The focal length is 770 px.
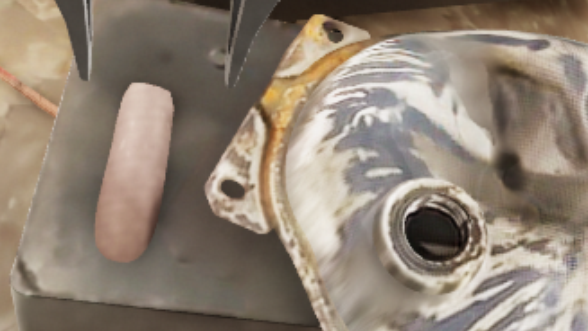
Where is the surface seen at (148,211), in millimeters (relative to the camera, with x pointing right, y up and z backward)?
(-90, -28, -515)

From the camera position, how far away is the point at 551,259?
41.5 cm

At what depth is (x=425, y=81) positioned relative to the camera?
0.47 m

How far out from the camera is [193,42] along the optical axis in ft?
1.88

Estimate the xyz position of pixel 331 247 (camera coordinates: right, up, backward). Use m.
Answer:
(0.023, -0.047, -0.449)

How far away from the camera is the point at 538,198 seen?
0.43 meters

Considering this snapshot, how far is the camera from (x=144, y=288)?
502mm

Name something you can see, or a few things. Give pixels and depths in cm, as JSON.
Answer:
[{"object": "fuel tank", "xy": [481, 184], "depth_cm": 44.7}]

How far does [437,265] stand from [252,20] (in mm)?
163

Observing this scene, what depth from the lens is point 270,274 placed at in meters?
0.52

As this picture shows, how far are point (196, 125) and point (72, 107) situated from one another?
8.1 cm

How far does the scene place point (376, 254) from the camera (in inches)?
16.81

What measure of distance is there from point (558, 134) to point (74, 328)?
341 millimetres

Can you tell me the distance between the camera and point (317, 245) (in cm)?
45.8
